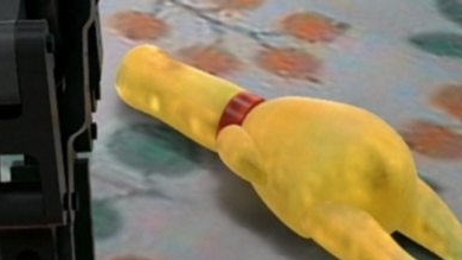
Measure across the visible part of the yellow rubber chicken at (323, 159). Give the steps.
Actual size ≈ 4.2 cm
Edges: (279, 218), (362, 109)
Size in the image = √((362 − 279)² + (218 − 109)²) = 137 px
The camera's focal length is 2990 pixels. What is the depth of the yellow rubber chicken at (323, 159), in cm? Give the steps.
Distance from the camera = focal length × actual size / size in the image = 2990 × 4.2 / 137 = 91.7 cm
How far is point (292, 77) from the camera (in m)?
0.99
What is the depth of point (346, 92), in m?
0.99
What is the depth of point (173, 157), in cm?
94.6
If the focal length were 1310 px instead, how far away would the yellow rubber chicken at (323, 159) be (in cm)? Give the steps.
Distance from the camera = focal length × actual size / size in the image = 1310 × 4.2 / 137 = 40.2 cm
